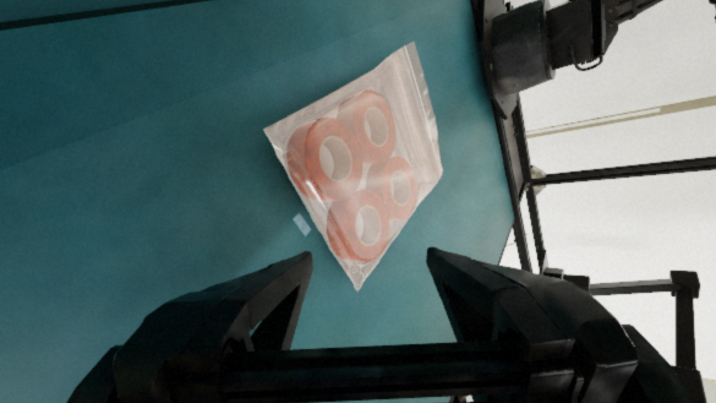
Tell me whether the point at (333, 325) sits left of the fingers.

Yep

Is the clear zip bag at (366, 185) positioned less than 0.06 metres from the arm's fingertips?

Nope

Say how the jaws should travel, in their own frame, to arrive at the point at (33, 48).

Left: 0.130 metres, then up: 0.095 metres, then forward: 0.006 metres

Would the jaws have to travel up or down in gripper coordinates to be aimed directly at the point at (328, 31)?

Up

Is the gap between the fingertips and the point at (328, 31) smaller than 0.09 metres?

Nope

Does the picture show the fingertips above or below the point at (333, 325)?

Above

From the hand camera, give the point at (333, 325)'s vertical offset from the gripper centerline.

Down: 0.096 metres

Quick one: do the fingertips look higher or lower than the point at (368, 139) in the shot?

Lower

